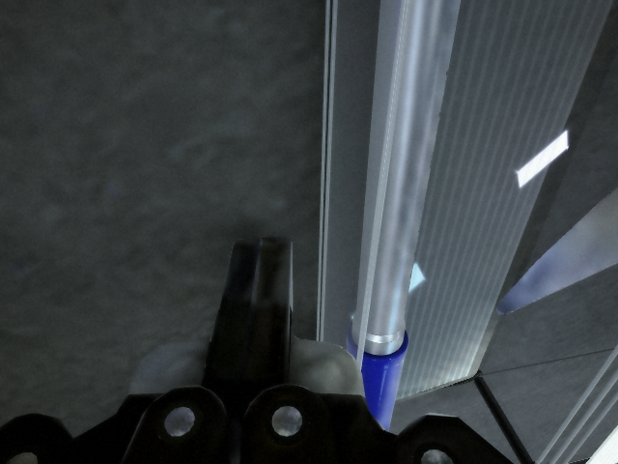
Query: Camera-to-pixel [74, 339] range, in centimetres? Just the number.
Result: 12
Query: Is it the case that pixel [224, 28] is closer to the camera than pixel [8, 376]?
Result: yes
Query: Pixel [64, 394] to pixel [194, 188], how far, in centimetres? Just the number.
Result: 9
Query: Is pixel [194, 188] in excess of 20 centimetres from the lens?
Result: no
